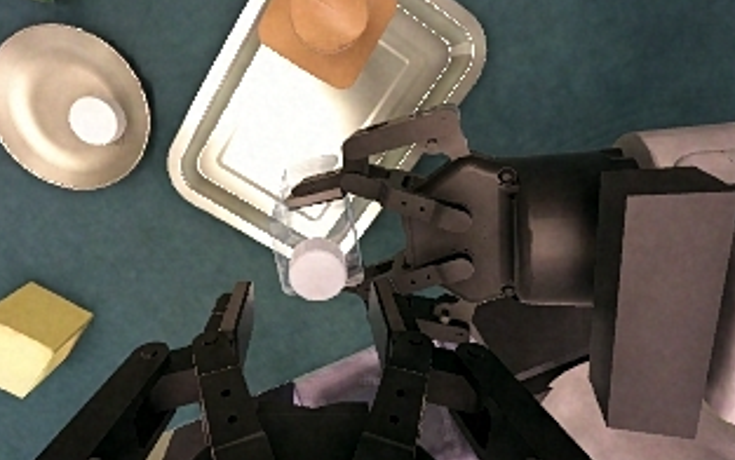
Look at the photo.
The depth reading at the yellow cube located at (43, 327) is 322 millimeters.
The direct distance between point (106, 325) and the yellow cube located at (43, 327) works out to 61 millimeters.
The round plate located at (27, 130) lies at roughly 293 millimeters from the camera.
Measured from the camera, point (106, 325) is 378 millimeters away.
